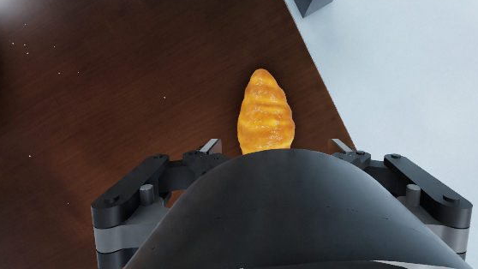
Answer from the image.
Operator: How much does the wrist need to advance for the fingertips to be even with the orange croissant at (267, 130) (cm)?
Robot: 6.9 cm.
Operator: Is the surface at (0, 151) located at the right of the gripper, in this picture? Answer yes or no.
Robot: No.
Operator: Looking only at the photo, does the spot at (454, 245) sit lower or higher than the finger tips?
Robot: Lower.
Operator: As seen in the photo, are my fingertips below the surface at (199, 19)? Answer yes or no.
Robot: Yes.
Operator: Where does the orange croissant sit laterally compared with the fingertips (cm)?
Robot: Left 0.6 cm.
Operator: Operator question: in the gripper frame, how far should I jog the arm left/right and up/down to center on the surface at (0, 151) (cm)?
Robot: Left 38.2 cm / down 4.1 cm.
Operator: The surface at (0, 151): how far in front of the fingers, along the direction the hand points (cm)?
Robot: 12.6 cm.
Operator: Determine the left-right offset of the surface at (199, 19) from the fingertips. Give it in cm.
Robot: Left 9.2 cm.
